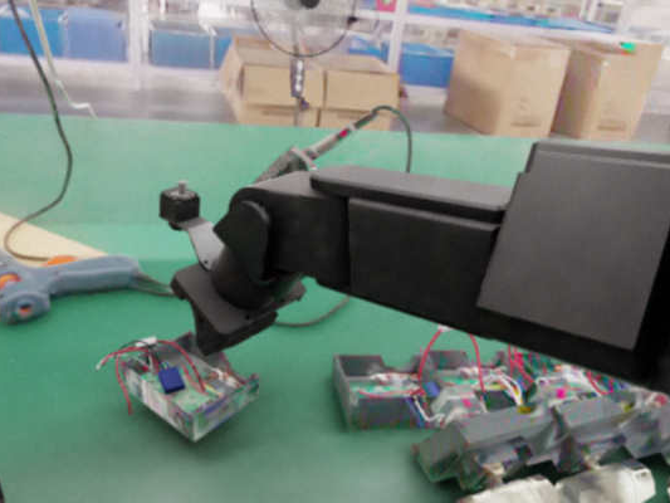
Question: How much extra depth does the standing fan at (284,13) have over the spot at (656,299)? In inches, please.
Answer: 80.5

Question: I need to know which of the spot at (629,406) and the spot at (59,294) is farther from the camera.
Answer: spot at (59,294)

Question: Determine whether the spot at (20,270) is located at a distance greater than 20 in from the camera.
Answer: yes

Question: At what distance from the camera does the spot at (329,185) appear? In inches, please.
Answer: 16.3

Question: What is the distance between the camera and the spot at (24,298)? In inches, please.
Answer: 25.8

Question: From the spot at (396,415), how far is the standing fan at (284,13)? In inches, please.
Answer: 80.0

Question: Looking at this photo, what's the depth of the spot at (396,415)? In inches, please.
Answer: 22.9

Question: Between the spot at (20,270) and the spot at (629,406), what's the distance? In inches, please.
Answer: 24.1

